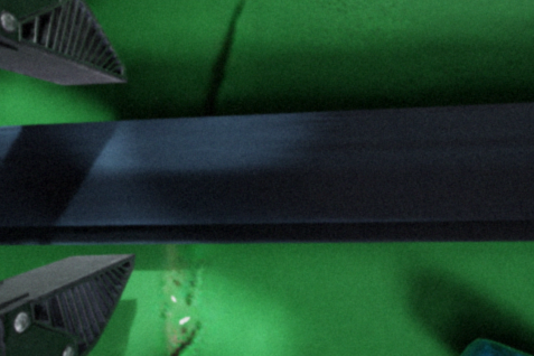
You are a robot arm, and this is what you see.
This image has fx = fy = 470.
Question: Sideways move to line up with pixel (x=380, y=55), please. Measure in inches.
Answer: Around 4.3 inches to the right.

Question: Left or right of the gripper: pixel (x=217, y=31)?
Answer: Easy: right.

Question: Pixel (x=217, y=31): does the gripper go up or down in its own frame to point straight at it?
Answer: The gripper should go up.

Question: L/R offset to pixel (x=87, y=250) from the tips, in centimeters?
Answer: Roughly 3.0 centimeters to the left for pixel (x=87, y=250).

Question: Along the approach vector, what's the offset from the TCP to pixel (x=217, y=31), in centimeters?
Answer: Close to 3.2 centimeters.

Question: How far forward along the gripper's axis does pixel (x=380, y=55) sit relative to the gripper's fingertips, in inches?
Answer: About 1.3 inches.

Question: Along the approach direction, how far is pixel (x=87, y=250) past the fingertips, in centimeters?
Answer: 3.3 centimeters along the approach axis.

